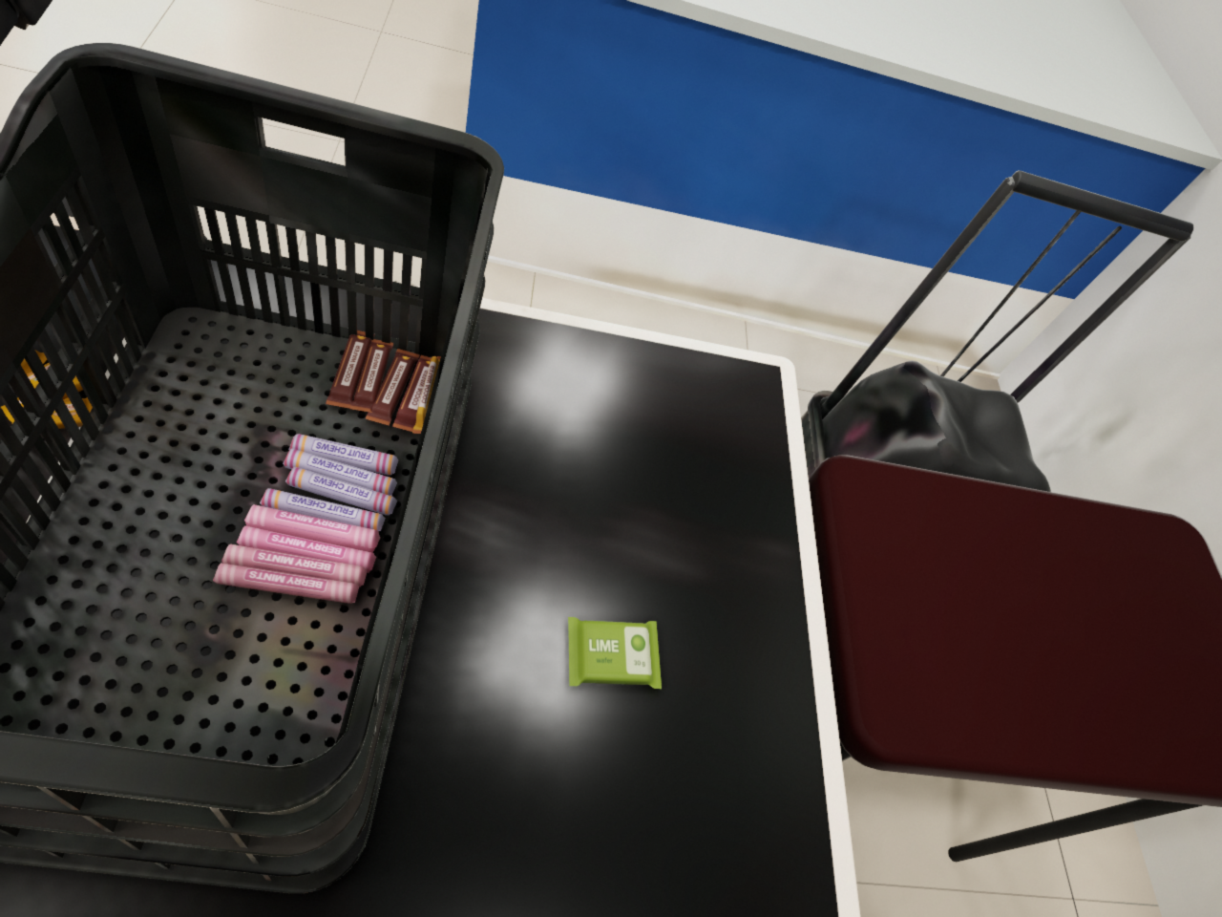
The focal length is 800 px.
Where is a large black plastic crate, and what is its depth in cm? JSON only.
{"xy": [140, 186], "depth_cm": 77.4}
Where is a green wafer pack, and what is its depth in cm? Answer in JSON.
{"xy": [588, 659], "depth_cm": 79.3}
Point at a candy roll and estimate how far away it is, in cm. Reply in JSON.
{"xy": [376, 500], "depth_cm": 81.7}
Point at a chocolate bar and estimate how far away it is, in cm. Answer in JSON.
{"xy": [375, 356], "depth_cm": 92.0}
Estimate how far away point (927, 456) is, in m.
1.37
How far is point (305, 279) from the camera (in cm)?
86.9
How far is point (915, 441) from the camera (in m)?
1.40
